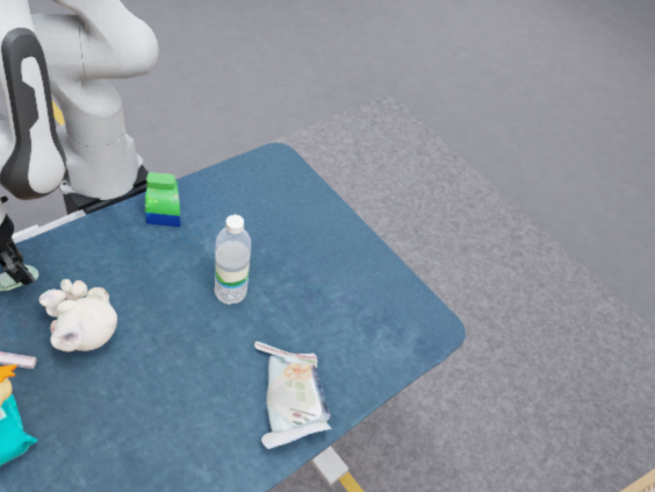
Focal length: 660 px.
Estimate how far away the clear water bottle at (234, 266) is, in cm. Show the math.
Actual span ≈ 6.2 cm
Opposite edges: (216, 266), (249, 266)
Apparent span = 249 − 216 = 33 px
Depth = focal length × actual span ÷ apparent span = 660 × 6.2 ÷ 33 = 124.0 cm
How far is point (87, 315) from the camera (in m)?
1.132
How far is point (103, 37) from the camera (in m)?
1.121
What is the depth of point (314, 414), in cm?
116.9
